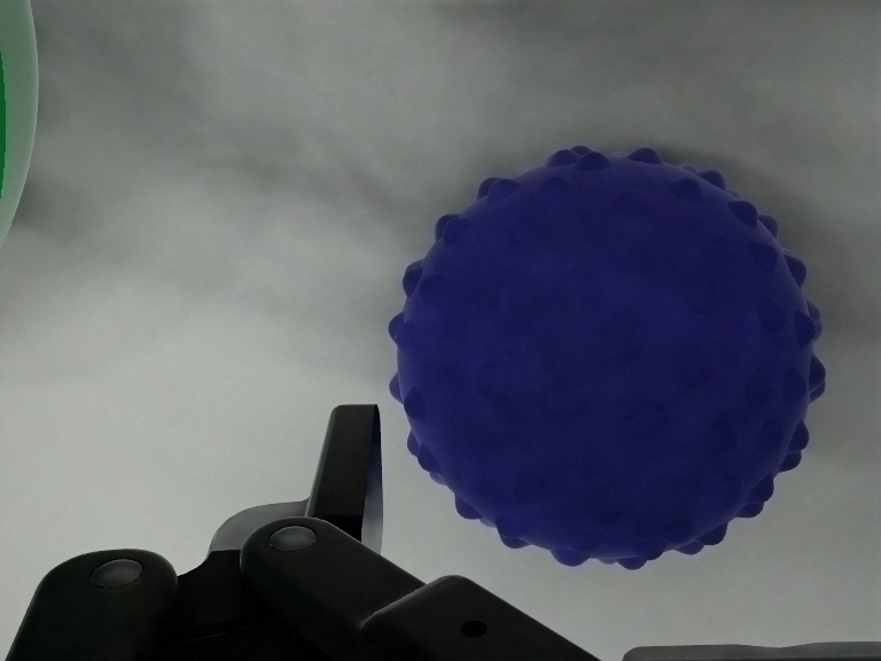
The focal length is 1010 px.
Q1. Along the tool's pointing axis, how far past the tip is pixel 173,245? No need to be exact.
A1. 8 centimeters more.

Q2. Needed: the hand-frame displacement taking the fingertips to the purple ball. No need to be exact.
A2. 0 centimeters left, 2 centimeters up and 1 centimeter forward.

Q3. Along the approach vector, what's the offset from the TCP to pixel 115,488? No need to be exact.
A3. Approx. 8 centimeters.

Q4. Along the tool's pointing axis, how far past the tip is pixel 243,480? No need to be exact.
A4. That'd be 8 centimeters.

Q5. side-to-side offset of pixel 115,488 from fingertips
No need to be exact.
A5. 12 centimeters left.

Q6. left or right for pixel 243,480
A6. Left, I think.

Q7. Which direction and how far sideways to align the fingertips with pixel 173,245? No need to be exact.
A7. About 9 centimeters left.

